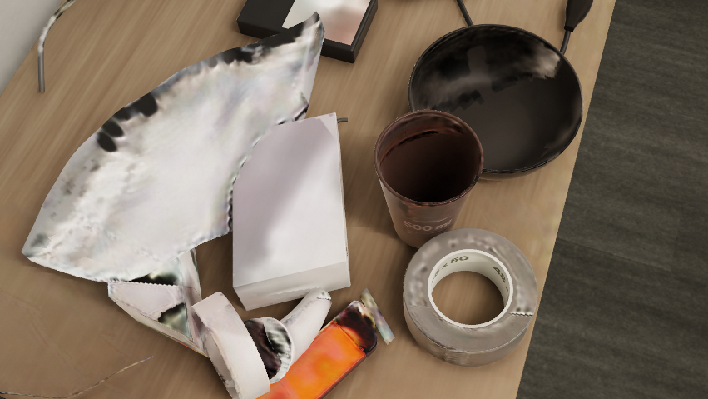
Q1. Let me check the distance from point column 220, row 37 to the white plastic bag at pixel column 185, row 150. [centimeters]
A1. 22.3

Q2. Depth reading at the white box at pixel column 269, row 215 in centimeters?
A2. 69.1

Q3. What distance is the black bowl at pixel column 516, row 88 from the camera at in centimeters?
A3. 80.8

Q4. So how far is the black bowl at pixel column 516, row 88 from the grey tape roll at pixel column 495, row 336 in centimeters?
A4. 28.7

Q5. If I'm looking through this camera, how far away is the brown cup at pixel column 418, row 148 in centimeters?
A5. 69.4

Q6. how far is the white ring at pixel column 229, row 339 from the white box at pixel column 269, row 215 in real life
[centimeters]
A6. 12.9

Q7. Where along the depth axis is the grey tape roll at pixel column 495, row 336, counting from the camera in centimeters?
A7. 65.1

